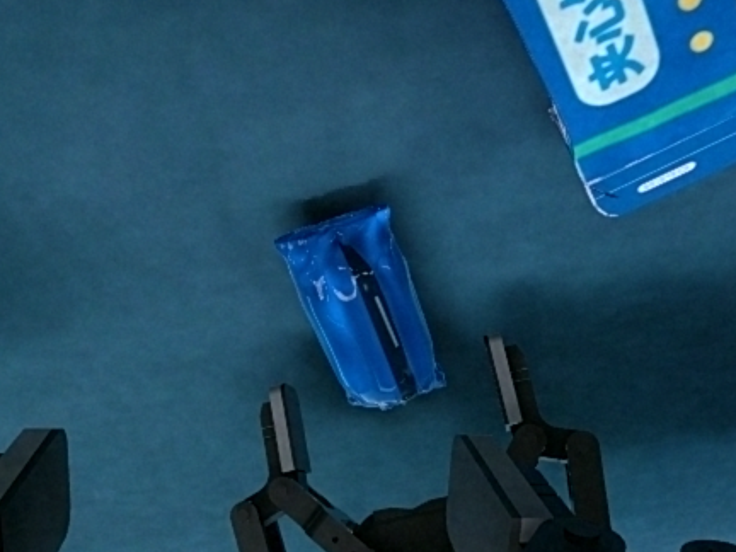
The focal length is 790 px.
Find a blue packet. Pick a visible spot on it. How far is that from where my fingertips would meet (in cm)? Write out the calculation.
Where the fingertips would meet: pixel (261, 472), depth ≈ 15.6 cm
Blue packet: pixel (360, 312), depth ≈ 29.0 cm
Forward = object depth − fingertip depth = 29.0 − 15.6 = 13.4 cm
Right of the fingertips ≈ 2.7 cm
Down from the fingertips ≈ -3.8 cm
Total distance = √(forward² + right² + down²) = √(13.4² + 2.7² + (-3.8)²) = 14.2 cm
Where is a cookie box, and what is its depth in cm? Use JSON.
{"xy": [672, 115], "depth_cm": 22.9}
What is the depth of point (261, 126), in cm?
28.2
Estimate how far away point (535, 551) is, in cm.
10.7
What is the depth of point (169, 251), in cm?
32.0
